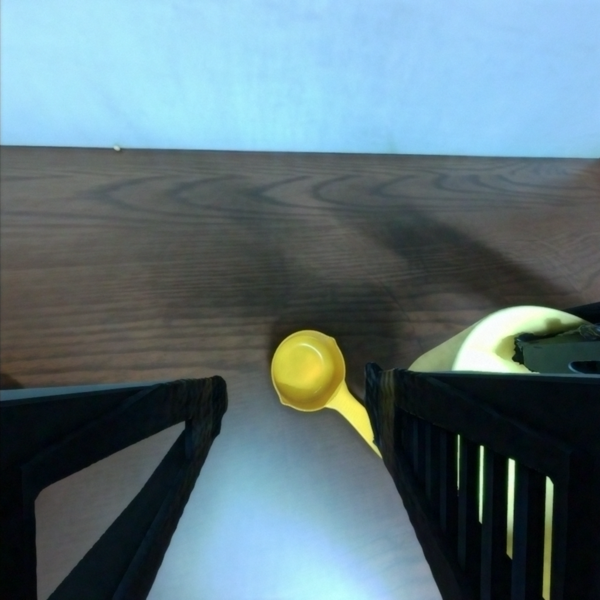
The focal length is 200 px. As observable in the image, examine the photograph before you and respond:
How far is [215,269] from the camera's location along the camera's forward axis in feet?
0.756

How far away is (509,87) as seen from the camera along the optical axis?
1.070 ft

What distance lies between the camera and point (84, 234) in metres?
0.227

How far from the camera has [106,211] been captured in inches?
9.60

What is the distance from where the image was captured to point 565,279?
0.303m

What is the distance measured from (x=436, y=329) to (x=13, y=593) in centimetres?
29.0

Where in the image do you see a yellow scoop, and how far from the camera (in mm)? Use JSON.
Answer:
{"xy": [320, 367], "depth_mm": 197}

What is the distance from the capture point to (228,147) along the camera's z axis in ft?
1.057

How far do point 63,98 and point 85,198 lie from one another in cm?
12.0

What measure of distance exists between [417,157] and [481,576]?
531 millimetres

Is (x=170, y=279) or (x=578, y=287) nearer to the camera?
(x=170, y=279)

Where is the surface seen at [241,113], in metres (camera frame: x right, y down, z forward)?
(-0.085, -0.272, 0.287)

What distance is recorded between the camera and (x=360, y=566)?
5.68 inches

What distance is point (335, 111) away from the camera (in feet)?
1.007

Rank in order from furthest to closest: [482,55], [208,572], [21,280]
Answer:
[482,55], [21,280], [208,572]

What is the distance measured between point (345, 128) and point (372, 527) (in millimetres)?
501

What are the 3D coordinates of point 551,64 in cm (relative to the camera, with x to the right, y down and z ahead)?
(39.5, -37.0, 30.9)

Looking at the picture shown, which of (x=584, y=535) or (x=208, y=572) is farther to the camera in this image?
(x=208, y=572)
